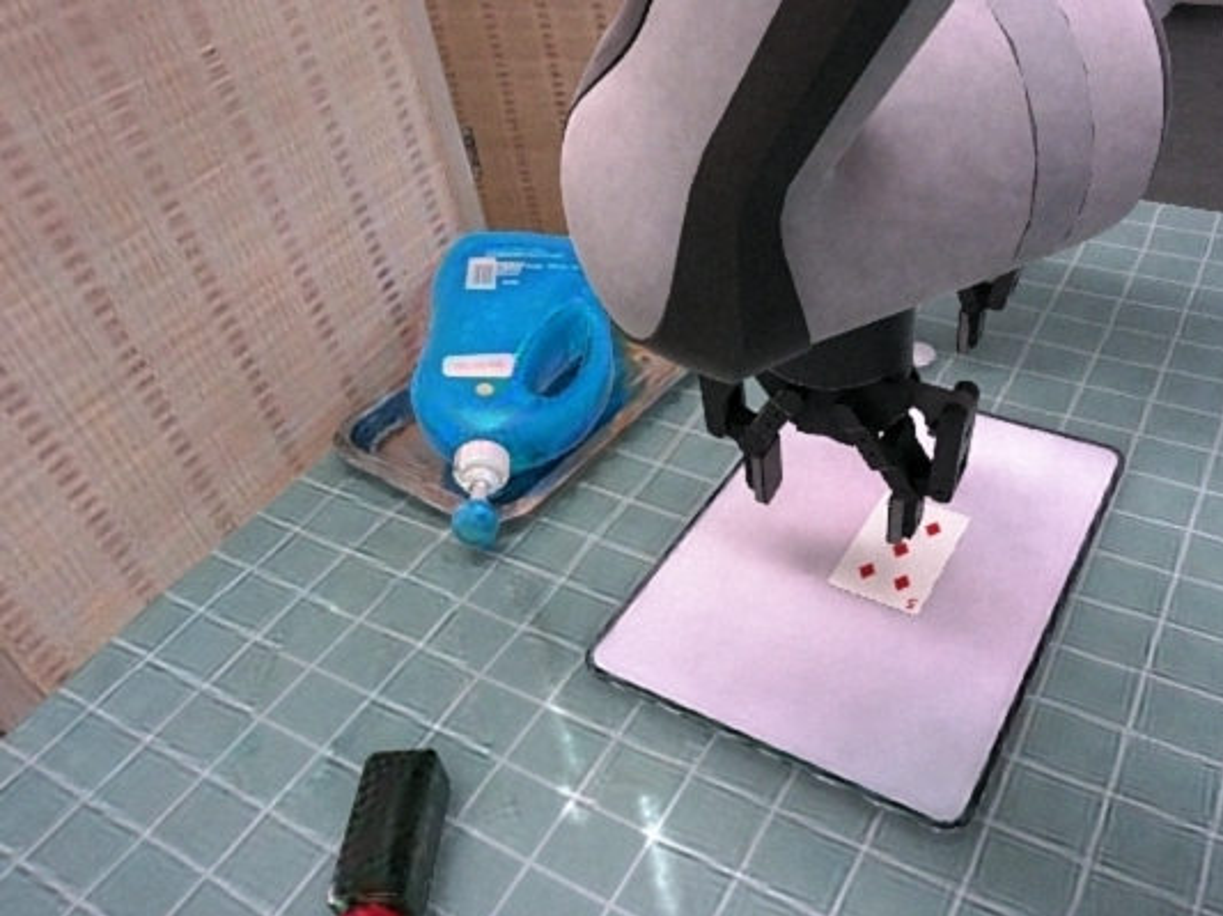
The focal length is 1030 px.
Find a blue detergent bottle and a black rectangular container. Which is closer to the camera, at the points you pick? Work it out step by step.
Blue detergent bottle: at (535, 329), depth ≈ 72.4 cm
Black rectangular container: at (398, 809), depth ≈ 48.3 cm
Comparison: 48.3 < 72.4
Closer: black rectangular container
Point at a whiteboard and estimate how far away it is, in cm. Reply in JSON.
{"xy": [896, 738], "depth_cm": 52.4}
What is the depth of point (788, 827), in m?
0.498
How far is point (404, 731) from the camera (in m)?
0.558
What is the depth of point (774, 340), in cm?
27.1
